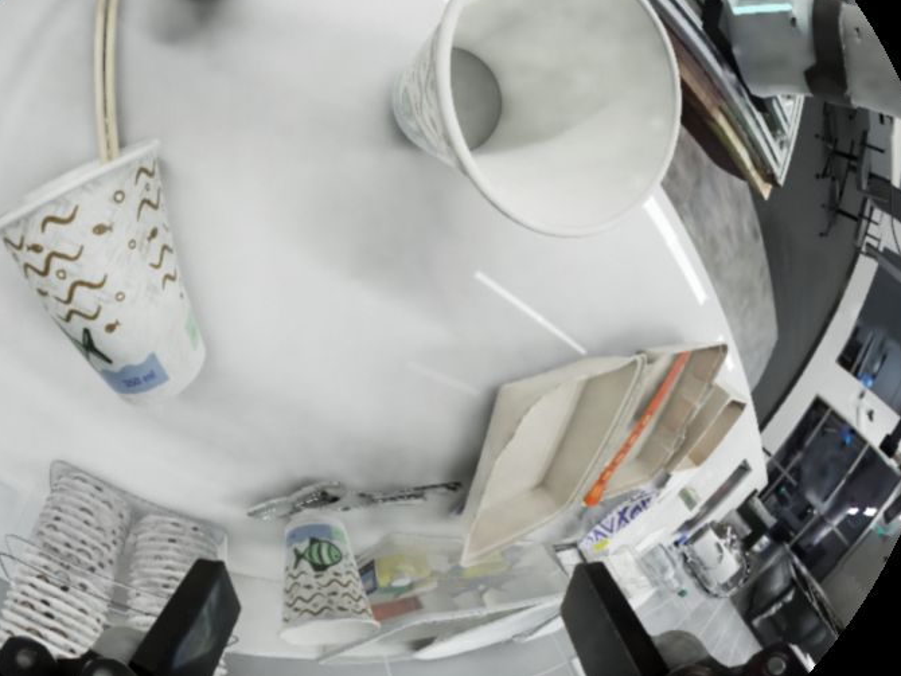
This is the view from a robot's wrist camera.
What move in the plane perpendicular to the gripper's axis makes the tool tip face the paper cup near <88, 233> head-on in centimeters? Left by 11 cm / up by 9 cm
how much further does the gripper need to advance to be level with the metal spoon near <272, 508>
In centimeters, please. 19 cm
Along the direction of approach, how far does the paper cup near <88, 233> lie ahead of the tips in centimeters? 3 cm
